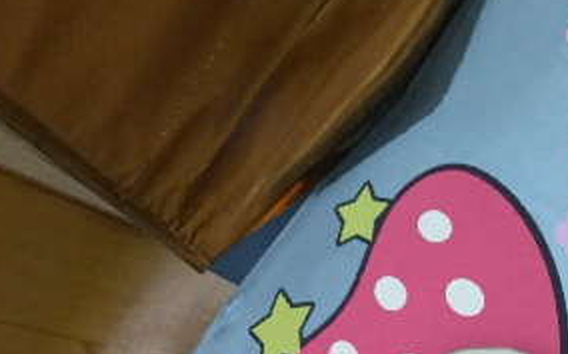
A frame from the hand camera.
[request] Of pixel (x=183, y=169) and pixel (x=375, y=59), which has the smaller depth? Format: JSON
[reply] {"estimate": "pixel (x=375, y=59)"}
[request] Checking: how far is pixel (x=243, y=93) from pixel (x=183, y=169) (cm)? Format: JSON
[reply] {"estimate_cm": 6.6}
[request] Next, the distance between pixel (x=109, y=27) and pixel (x=173, y=21). Use cm. Format: JSON
[reply] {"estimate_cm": 3.9}
[request] Distance of pixel (x=173, y=21) from the lens (cm)? Format: JSON
[reply] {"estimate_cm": 40.8}
[request] Is it pixel (x=353, y=137) or pixel (x=113, y=185) that's farther from the camera? Format: JSON
[reply] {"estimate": "pixel (x=113, y=185)"}
